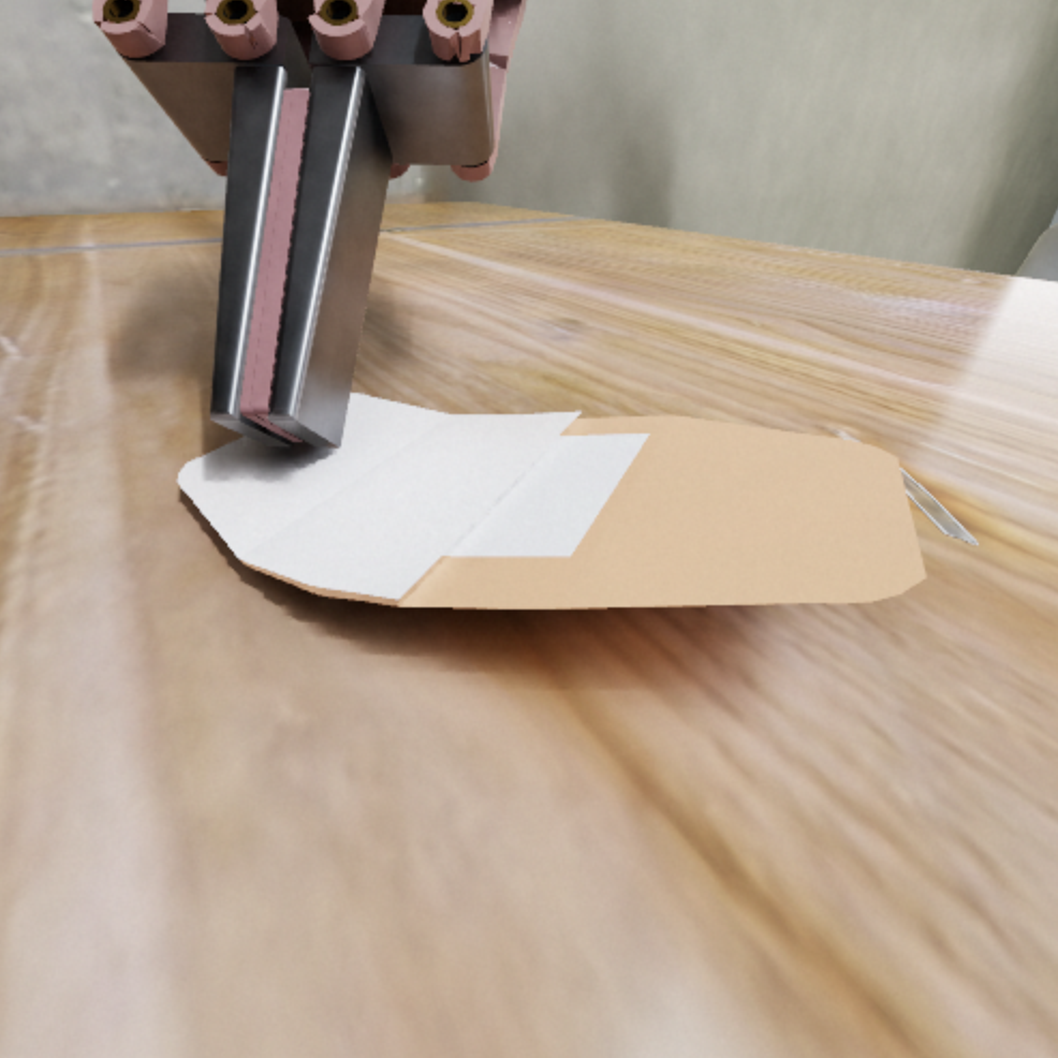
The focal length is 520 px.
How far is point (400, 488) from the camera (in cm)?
7.8
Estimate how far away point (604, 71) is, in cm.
67.6
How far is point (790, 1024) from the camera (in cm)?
3.4
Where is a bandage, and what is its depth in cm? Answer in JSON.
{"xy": [346, 518], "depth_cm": 7.2}
